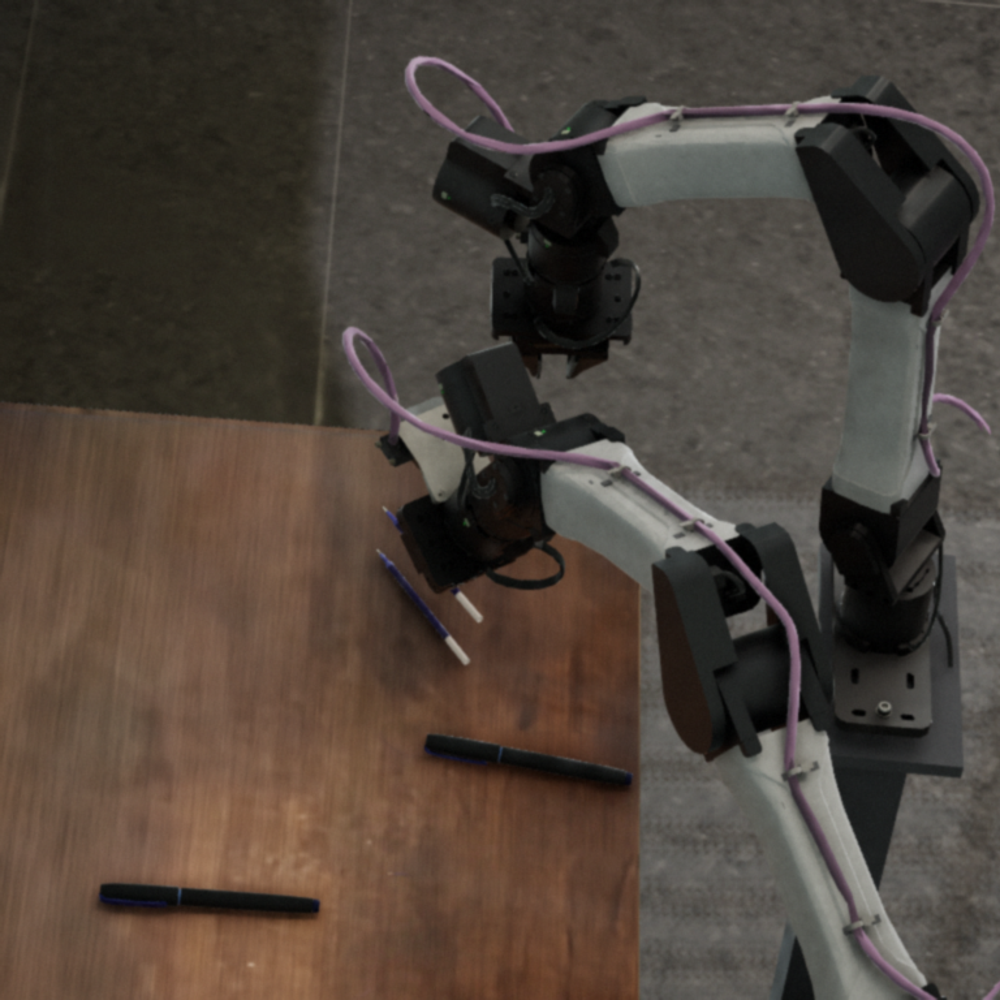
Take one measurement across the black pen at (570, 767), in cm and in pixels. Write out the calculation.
Real size ≈ 9.4 cm
Endpoints: (501, 754), (631, 779)
Apparent size = sqrt((631 - 501)^2 + (779 - 754)^2) = 132 px
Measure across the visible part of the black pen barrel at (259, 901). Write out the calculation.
Real size ≈ 9.5 cm
Endpoints: (179, 896), (318, 906)
Apparent size = sqrt((318 - 179)^2 + (906 - 896)^2) = 139 px
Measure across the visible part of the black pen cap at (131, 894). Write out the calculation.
Real size ≈ 5.4 cm
Endpoints: (98, 893), (178, 897)
Apparent size = sqrt((178 - 98)^2 + (897 - 893)^2) = 80 px
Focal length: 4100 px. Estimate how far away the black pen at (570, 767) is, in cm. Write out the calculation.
Distance from the camera = focal length * real size / apparent size = 4100 * 9.4 / 132 = 292.0 cm
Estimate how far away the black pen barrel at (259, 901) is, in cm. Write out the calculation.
Distance from the camera = focal length * real size / apparent size = 4100 * 9.5 / 139 = 280.2 cm
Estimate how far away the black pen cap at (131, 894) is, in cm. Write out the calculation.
Distance from the camera = focal length * real size / apparent size = 4100 * 5.4 / 80 = 276.8 cm
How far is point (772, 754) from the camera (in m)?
2.580
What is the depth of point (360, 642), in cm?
299.0
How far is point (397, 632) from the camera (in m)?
3.001
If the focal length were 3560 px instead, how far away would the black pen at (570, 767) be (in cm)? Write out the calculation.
Distance from the camera = focal length * real size / apparent size = 3560 * 9.4 / 132 = 253.5 cm
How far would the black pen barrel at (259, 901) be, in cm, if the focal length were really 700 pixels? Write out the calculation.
Distance from the camera = focal length * real size / apparent size = 700 * 9.5 / 139 = 47.8 cm
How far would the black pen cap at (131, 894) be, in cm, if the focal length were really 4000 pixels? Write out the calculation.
Distance from the camera = focal length * real size / apparent size = 4000 * 5.4 / 80 = 270.0 cm
